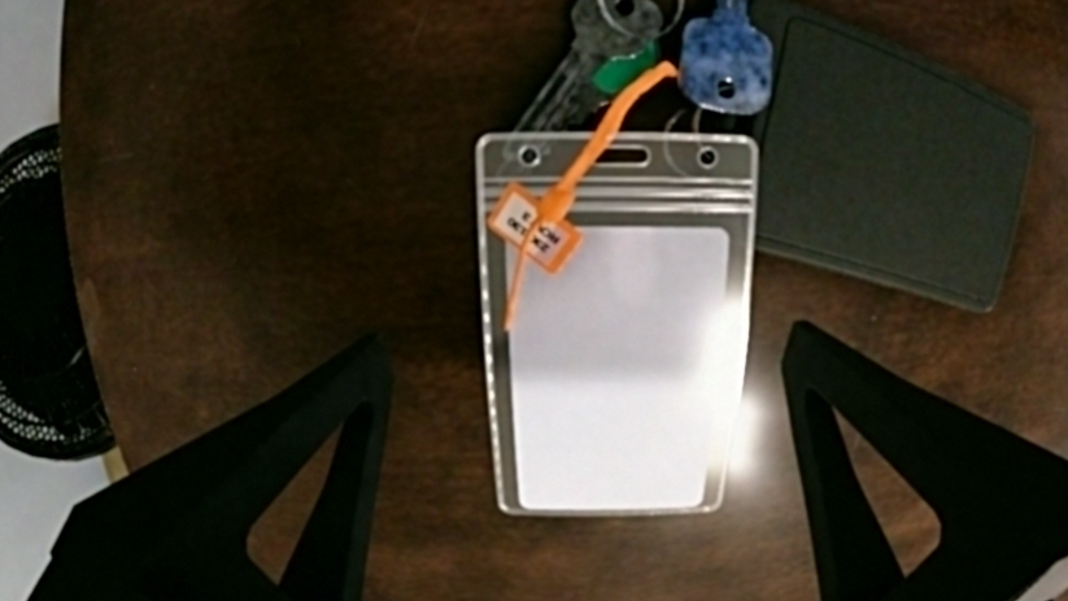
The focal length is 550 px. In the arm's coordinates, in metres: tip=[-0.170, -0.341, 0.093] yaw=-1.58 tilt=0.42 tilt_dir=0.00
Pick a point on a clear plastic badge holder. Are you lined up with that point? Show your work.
Clear plastic badge holder: pixel (607, 356)
Going straight down, the gripper lands at: (585, 325)
Gap right in the image ≈ 0.006 m
Gap up in the image ≈ -0.009 m
Image right, in the arm's axes = (cos(yaw), sin(yaw)) = (cos(-1.58), sin(-1.58)) = (-0.009, -1.000)
Image up, in the arm's axes = (-sin(yaw), cos(yaw)) = (1.000, -0.009)
Move = gap right × image right + gap up × image up = 0.006 × (-0.009, -1.000) + (-0.009) × (1.000, -0.009) = (-0.009, -0.006) m
Goal = tip + move = (-0.170, -0.341) + (-0.009, -0.006) = (-0.179, -0.347) m
Distance to move = √((-0.009)² + (-0.006)²) = 0.011 m
Lined up (within 0.02 m)? 0.011 < 0.02, so yes
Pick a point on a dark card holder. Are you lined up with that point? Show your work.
Dark card holder: pixel (925, 221)
Going straight down, the gripper lands at: (585, 325)
Gap right in the image ≈ 0.095 m
Gap up in the image ≈ 0.027 m
Image right, in the arm's axes = (cos(yaw), sin(yaw)) = (cos(-1.58), sin(-1.58)) = (-0.009, -1.000)
Image up, in the arm's axes = (-sin(yaw), cos(yaw)) = (1.000, -0.009)
Move = gap right × image right + gap up × image up = 0.095 × (-0.009, -1.000) + 0.027 × (1.000, -0.009) = (0.026, -0.095) m
Goal = tip + move = (-0.170, -0.341) + (0.026, -0.095) = (-0.144, -0.436) m
Distance to move = √(0.026² + (-0.095)²) = 0.098 m
Lined up (within 0.02 m)? 0.098 ≥ 0.02, so no
